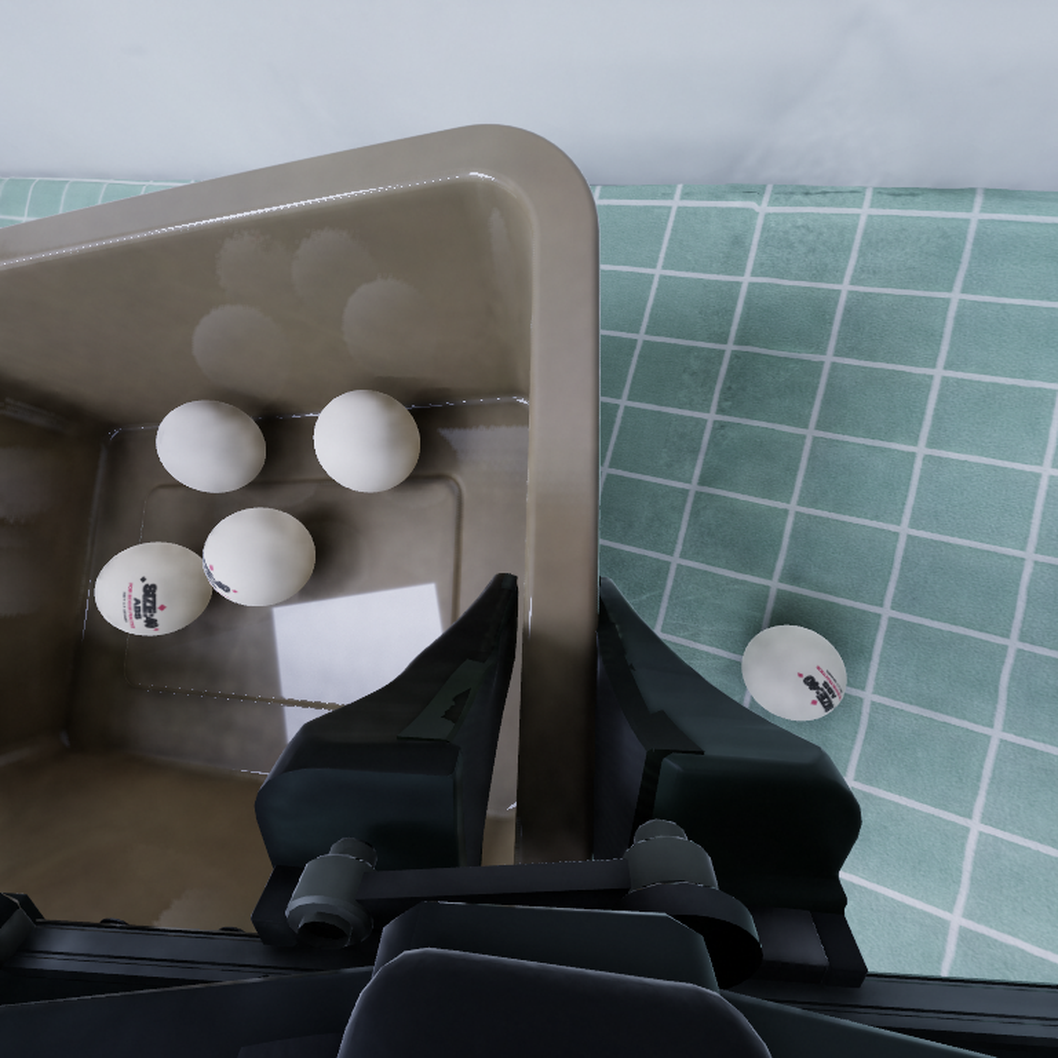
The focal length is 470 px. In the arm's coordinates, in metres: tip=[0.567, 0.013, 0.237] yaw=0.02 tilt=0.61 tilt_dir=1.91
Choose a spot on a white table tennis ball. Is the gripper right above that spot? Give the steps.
White table tennis ball: at (796, 689)
Where the gripper would land: (606, 601)
Error right in the image ≈ 0.080 m
Error up in the image ≈ -0.031 m
Image right, in the arm's axes = (cos(yaw), sin(yaw)) = (cos(0.02), sin(0.02)) = (1.000, 0.020)
Image up, in the arm's axes = (-sin(yaw), cos(yaw)) = (-0.020, 1.000)
Move = error right × image right + error up × image up = 0.080 × (1.000, 0.020) + (-0.031) × (-0.020, 1.000) = (0.081, -0.029) m
Goal = tip + move = (0.567, 0.013) + (0.081, -0.029) = (0.648, -0.016) m
Distance to move = √(0.081² + (-0.029)²) = 0.086 m
Lined up (within 0.02 m)? 0.086 ≥ 0.02, so no
